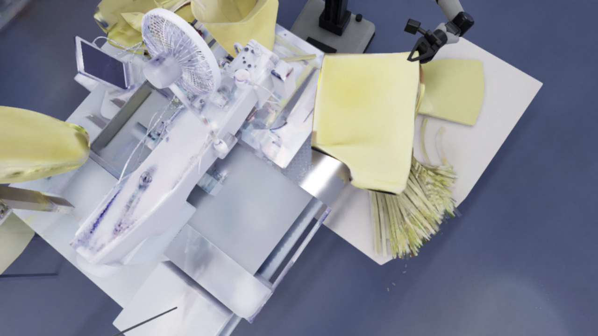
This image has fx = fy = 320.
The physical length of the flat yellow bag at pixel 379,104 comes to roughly 446 mm.
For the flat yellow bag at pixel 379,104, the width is 316 mm.
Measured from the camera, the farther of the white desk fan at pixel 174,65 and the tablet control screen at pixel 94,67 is the tablet control screen.
